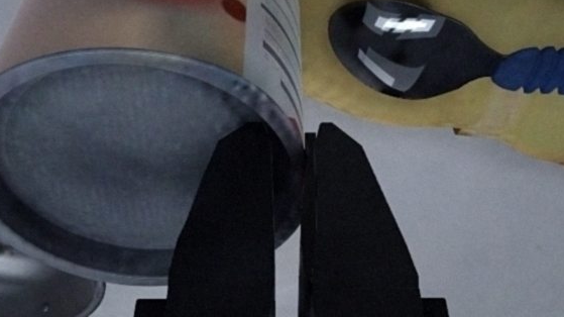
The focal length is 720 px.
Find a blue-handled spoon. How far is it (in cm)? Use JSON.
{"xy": [372, 28], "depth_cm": 19.9}
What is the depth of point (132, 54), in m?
0.113
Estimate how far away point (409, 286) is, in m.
0.105
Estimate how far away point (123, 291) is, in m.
0.340
